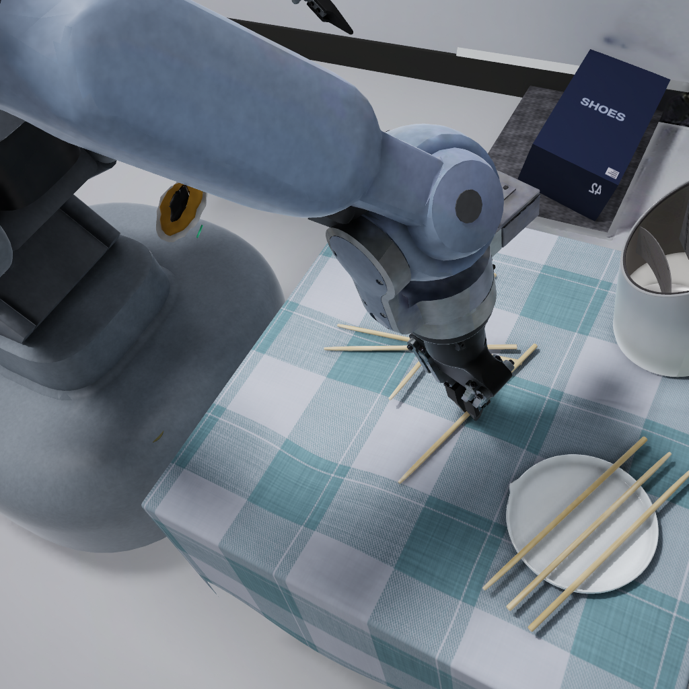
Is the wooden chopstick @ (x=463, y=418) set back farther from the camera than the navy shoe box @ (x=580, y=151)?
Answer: No
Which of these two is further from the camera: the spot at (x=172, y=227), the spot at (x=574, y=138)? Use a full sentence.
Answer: Of the spot at (x=172, y=227) and the spot at (x=574, y=138), the one farther from the camera is the spot at (x=574, y=138).
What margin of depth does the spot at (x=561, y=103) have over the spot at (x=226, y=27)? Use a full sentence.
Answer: The offset in depth of the spot at (x=561, y=103) relative to the spot at (x=226, y=27) is 1107 mm.
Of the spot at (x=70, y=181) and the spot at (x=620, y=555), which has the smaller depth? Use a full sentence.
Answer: Measured from the camera, the closer of the spot at (x=70, y=181) and the spot at (x=620, y=555) is the spot at (x=620, y=555).
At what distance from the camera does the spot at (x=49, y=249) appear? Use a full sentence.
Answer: From where the picture was taken, the spot at (x=49, y=249) is about 1006 mm away.
